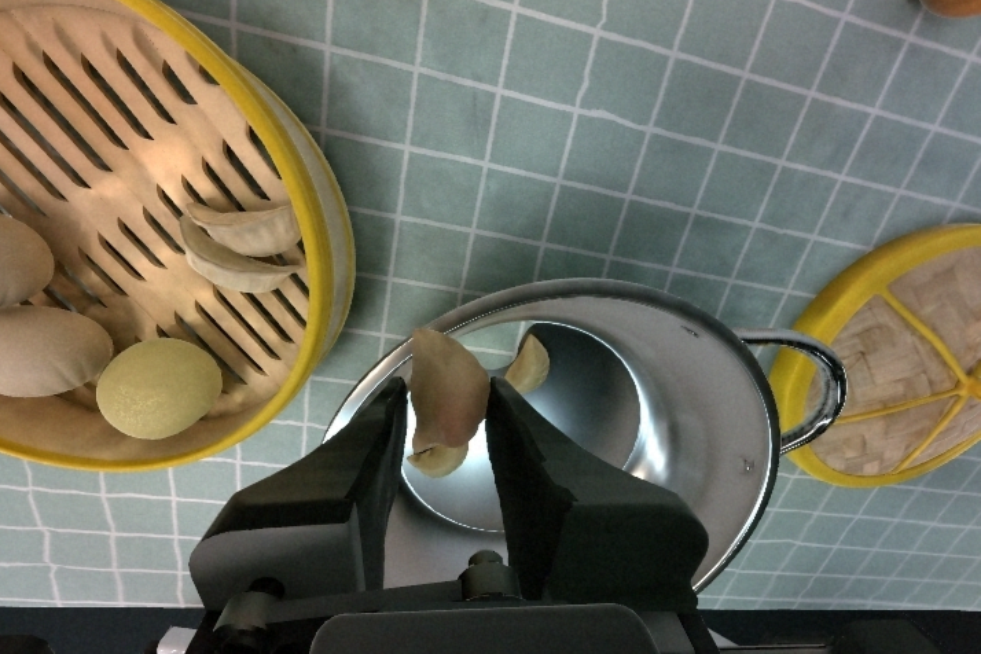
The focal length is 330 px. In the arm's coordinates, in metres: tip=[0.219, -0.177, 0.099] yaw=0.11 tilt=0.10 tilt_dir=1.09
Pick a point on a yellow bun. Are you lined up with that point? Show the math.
Yellow bun: pixel (147, 384)
Where the gripper would land: (440, 325)
Error right in the picture: about -0.144 m
Error up in the picture: about -0.020 m
Picture right, in the arm's axes = (cos(yaw), sin(yaw)) = (cos(0.11), sin(0.11)) = (0.994, 0.110)
Picture up, in the arm's axes = (-sin(yaw), cos(yaw)) = (-0.110, 0.994)
Move = error right * picture right + error up * picture up = -0.144 * (0.994, 0.110) + (-0.020) * (-0.110, 0.994) = (-0.141, -0.036) m
Target = tip + move = (0.219, -0.177) + (-0.141, -0.036) = (0.078, -0.213) m
Distance to move = sqrt((-0.141)^2 + (-0.036)^2) = 0.146 m
Lined up (within 0.02 m)? 0.146 >= 0.02, so no
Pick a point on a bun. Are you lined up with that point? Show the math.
Bun: pixel (50, 348)
Where the gripper would land: (440, 325)
Error right in the picture: about -0.180 m
Error up in the picture: about -0.001 m
Picture right, in the arm's axes = (cos(yaw), sin(yaw)) = (cos(0.11), sin(0.11)) = (0.994, 0.110)
Picture up, in the arm's axes = (-sin(yaw), cos(yaw)) = (-0.110, 0.994)
Move = error right * picture right + error up * picture up = -0.180 * (0.994, 0.110) + (-0.001) * (-0.110, 0.994) = (-0.179, -0.021) m
Target = tip + move = (0.219, -0.177) + (-0.179, -0.021) = (0.040, -0.198) m
Distance to move = sqrt((-0.179)^2 + (-0.021)^2) = 0.180 m
Lined up (within 0.02 m)? 0.180 >= 0.02, so no
